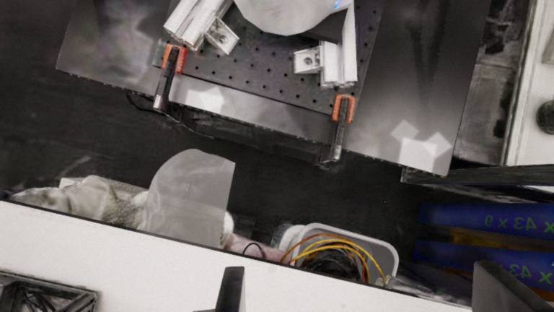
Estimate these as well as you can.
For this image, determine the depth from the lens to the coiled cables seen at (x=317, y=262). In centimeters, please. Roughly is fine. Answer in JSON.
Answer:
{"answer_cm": 107}
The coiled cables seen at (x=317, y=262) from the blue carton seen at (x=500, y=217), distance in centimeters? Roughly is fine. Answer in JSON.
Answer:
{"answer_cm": 53}
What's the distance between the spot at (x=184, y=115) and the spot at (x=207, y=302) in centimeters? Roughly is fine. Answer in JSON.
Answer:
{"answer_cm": 36}
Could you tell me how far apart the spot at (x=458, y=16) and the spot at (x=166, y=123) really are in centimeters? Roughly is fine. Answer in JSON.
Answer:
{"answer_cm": 129}
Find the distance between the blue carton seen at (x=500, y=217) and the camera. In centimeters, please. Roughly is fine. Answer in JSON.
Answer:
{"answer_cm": 114}
